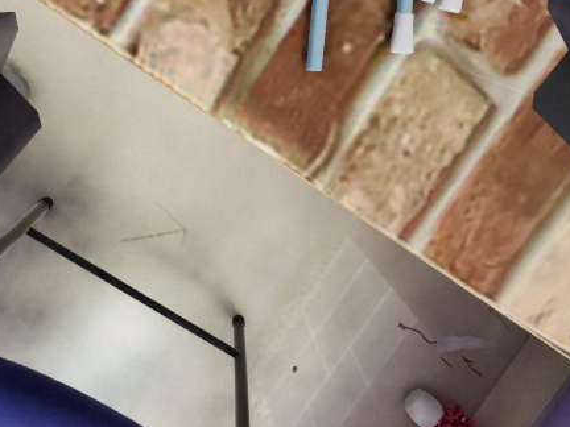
**Question:** How much further from the camera does the point at (29, 152) appear to be than the point at (238, 120), in inches?
**Answer:** 28.9 in

**Question:** Estimate the true distance between the point at (119, 276) and the point at (234, 256). I need it in inches.
**Answer:** 7.8 in

**Question:** The point at (66, 137) is less than 20 in from camera, true?
**Answer:** no

**Question:** please estimate depth for the point at (54, 290)
I need it in inches.
**Answer:** 42.7 in

